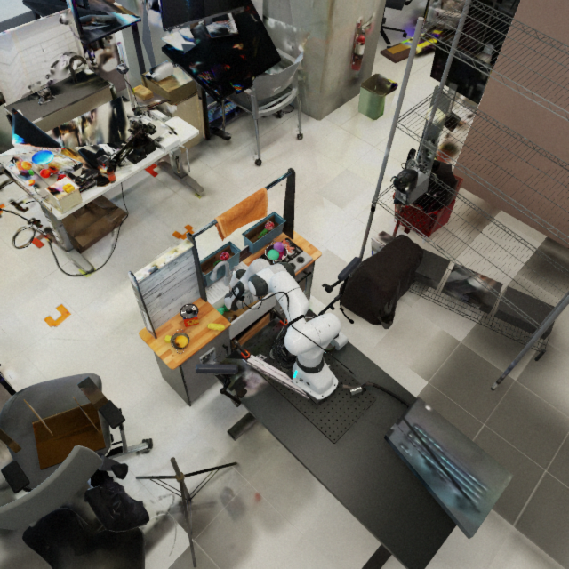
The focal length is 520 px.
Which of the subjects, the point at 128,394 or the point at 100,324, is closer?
the point at 128,394

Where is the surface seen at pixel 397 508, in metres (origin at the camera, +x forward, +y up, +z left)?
(2.140, -0.925, -0.467)

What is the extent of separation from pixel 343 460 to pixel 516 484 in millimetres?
1298

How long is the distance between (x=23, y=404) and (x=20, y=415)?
5.3 centimetres

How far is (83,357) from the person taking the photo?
3.262 metres

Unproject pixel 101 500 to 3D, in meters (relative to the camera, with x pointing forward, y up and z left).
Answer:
(2.343, -0.977, 0.824)

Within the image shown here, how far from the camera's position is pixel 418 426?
7.543 feet

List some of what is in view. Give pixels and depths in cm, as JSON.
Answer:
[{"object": "black desk", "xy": [442, 471], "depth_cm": 218.4}, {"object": "teal planter", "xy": [256, 242], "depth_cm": 291.7}, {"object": "orange towel", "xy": [244, 210], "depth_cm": 261.4}]

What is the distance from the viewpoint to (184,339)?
2.654 m

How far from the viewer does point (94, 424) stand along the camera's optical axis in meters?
2.469

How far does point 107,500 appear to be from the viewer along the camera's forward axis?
7.740 ft

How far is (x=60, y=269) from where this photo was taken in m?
3.656

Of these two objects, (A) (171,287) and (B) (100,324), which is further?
(B) (100,324)

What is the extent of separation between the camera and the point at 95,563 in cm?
252.3

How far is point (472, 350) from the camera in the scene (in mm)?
3414

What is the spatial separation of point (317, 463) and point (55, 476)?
1036 mm

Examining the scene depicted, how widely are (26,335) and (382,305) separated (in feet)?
7.534

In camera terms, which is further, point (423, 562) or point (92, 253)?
point (92, 253)
